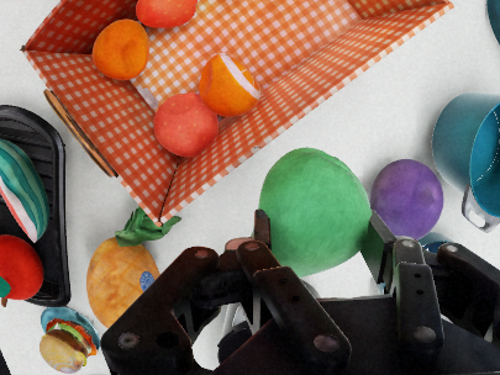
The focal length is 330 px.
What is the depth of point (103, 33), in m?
0.234
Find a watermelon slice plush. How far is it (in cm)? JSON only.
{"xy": [9, 159], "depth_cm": 28.5}
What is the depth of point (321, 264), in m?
0.153
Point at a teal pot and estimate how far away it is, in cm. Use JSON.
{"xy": [488, 156], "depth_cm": 30.7}
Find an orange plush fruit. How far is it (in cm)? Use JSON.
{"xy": [221, 91], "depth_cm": 24.1}
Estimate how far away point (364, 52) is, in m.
0.205
